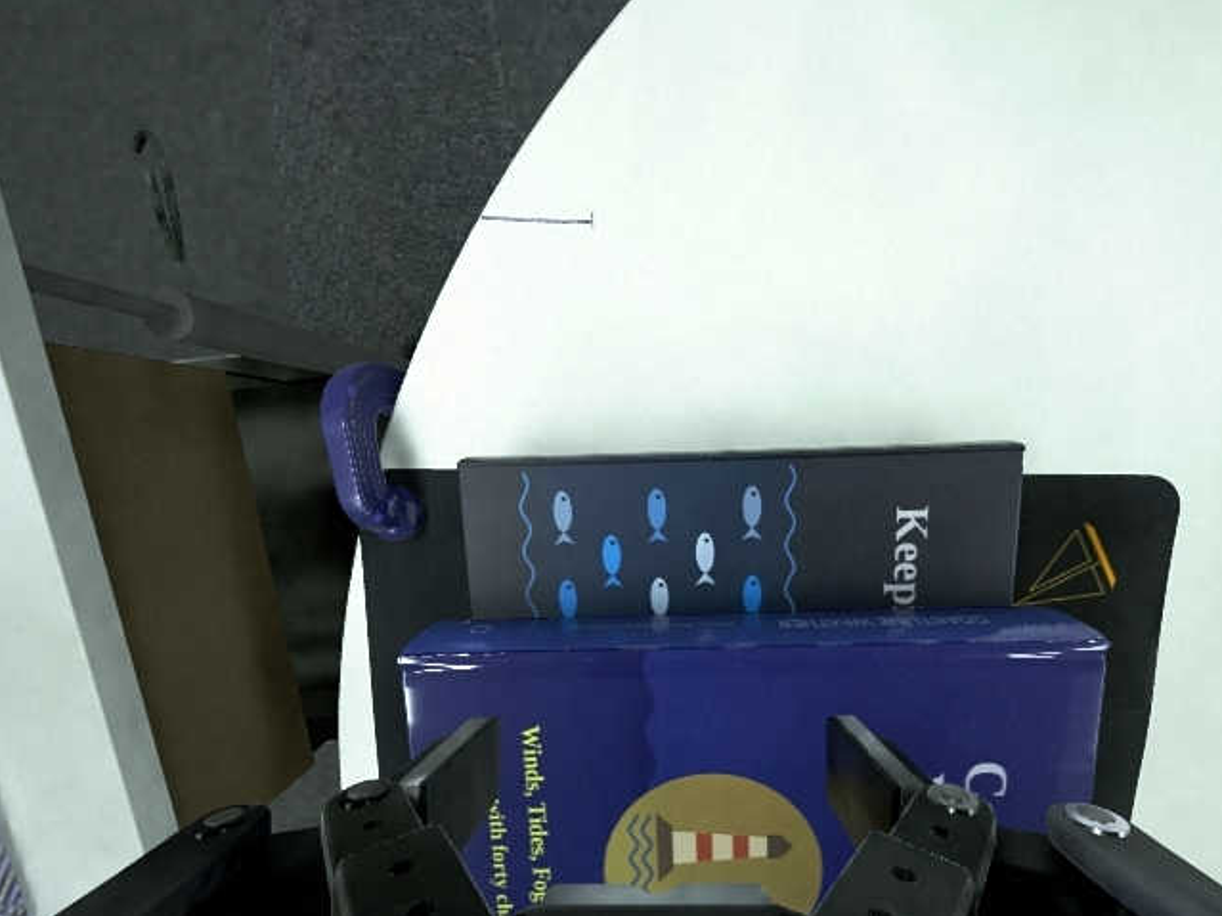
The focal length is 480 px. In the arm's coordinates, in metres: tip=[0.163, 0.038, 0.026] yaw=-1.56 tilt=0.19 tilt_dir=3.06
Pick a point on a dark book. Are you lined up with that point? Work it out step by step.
Dark book: at (519, 547)
Spot straight below the gripper: (666, 668)
Error right in the image: about -0.064 m
Error up in the image: about 0.038 m
Image right, in the arm's axes = (cos(yaw), sin(yaw)) = (cos(-1.56), sin(-1.56)) = (0.011, -1.000)
Image up, in the arm's axes = (-sin(yaw), cos(yaw)) = (1.000, 0.011)
Move = error right * image right + error up * image up = -0.064 * (0.011, -1.000) + 0.038 * (1.000, 0.011) = (0.037, 0.064) m
Target = tip + move = (0.163, 0.038) + (0.037, 0.064) = (0.200, 0.102) m
Distance to move = sqrt(0.037^2 + 0.064^2) = 0.074 m
Lined up (within 0.02 m)? 0.074 >= 0.02, so no
